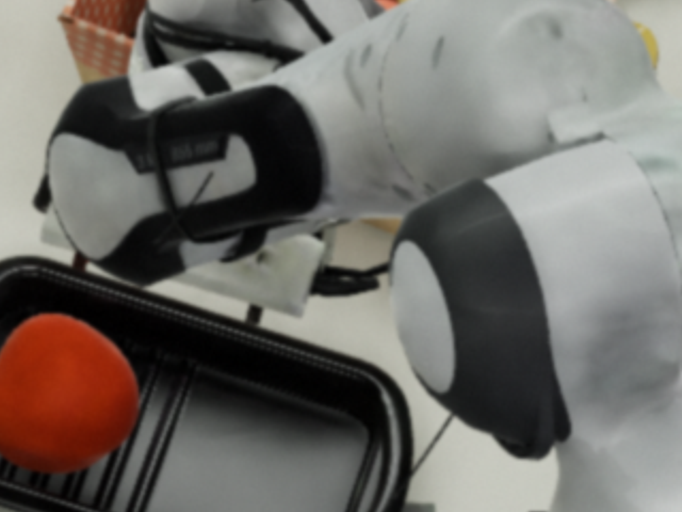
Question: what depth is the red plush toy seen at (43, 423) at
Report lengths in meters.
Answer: roughly 4.50 m

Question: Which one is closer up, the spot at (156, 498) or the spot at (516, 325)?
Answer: the spot at (516, 325)

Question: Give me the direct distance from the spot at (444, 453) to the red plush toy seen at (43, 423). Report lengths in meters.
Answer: roughly 0.23 m

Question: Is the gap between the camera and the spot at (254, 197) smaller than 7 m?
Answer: yes

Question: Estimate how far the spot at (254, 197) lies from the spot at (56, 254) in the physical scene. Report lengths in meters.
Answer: roughly 0.62 m

